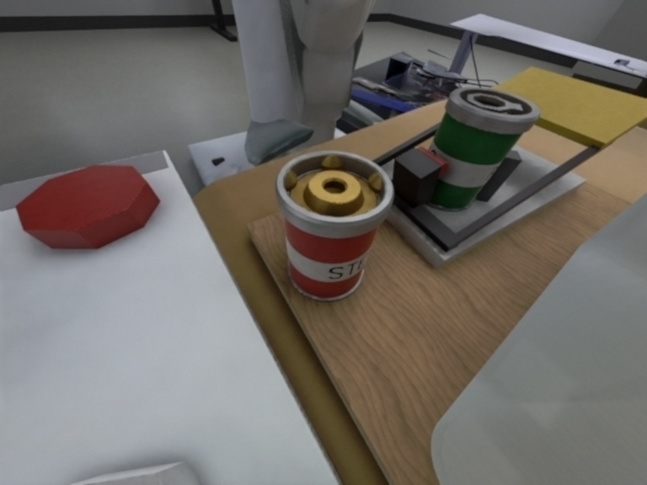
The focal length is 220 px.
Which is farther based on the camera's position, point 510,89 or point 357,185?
point 510,89

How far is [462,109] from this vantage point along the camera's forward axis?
133 mm

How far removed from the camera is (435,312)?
13.7 centimetres

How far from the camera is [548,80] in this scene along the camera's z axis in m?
0.205

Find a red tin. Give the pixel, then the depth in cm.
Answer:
[334, 271], 11.2 cm

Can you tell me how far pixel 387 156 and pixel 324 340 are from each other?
0.545 feet

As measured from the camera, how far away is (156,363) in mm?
93

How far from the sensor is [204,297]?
0.369 feet

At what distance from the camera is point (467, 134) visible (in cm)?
13.8

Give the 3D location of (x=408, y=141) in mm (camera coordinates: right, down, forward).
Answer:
(80, -95, 206)

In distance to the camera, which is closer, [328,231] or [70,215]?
[328,231]

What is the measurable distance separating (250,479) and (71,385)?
81 millimetres

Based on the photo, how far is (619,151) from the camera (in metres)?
0.310

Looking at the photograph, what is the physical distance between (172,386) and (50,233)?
106mm

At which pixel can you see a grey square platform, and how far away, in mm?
[523,183], 210 mm

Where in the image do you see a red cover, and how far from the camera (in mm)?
(69, 207), 123 mm

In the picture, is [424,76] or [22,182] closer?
[22,182]

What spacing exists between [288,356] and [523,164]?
297 millimetres

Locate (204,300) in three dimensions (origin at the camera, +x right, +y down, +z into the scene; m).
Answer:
(-0.061, 0.029, 0.112)

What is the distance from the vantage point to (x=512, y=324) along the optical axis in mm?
135
